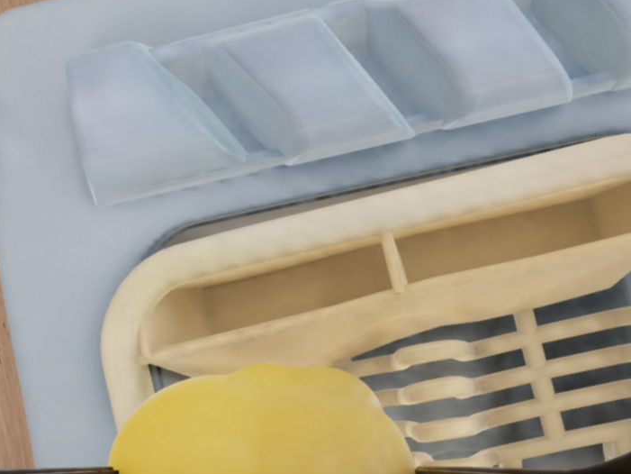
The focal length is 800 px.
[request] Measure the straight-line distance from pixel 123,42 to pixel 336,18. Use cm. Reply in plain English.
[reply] About 4.1 cm, straight-line.
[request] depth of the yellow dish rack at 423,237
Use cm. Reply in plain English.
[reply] Looks like 19.9 cm.
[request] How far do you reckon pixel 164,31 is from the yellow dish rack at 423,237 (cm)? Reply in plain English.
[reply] roughly 7.9 cm
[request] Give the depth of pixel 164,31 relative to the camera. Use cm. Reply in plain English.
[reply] It's roughly 17.1 cm from the lens.
